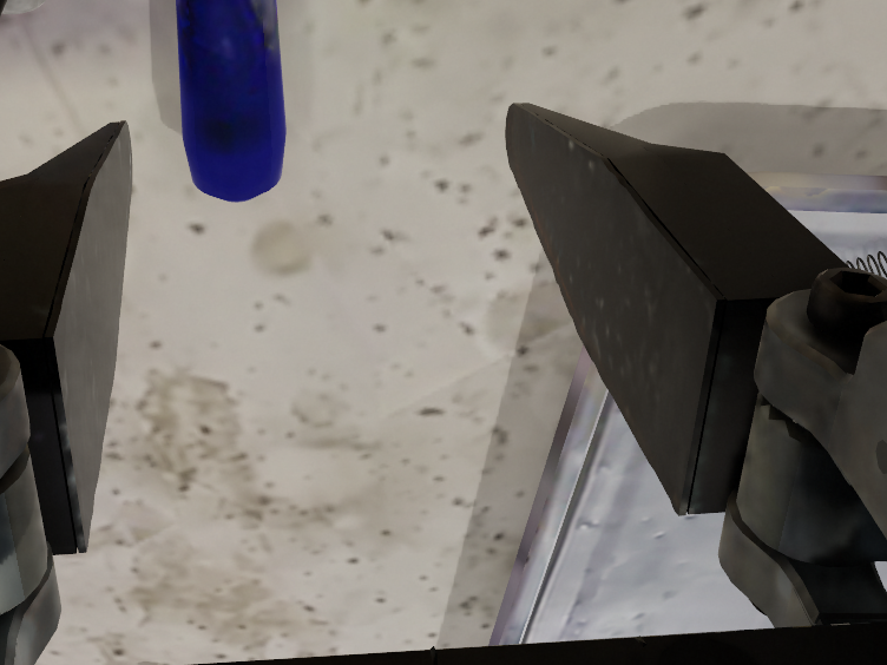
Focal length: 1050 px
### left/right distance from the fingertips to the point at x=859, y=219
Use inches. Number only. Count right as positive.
6.9

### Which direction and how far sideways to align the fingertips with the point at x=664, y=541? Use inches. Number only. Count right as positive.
5.9

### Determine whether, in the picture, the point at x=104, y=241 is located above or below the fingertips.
below

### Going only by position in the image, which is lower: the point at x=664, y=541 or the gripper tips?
the point at x=664, y=541

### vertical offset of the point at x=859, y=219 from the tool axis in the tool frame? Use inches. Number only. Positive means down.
3.6

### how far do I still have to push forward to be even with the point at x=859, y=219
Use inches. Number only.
5.7

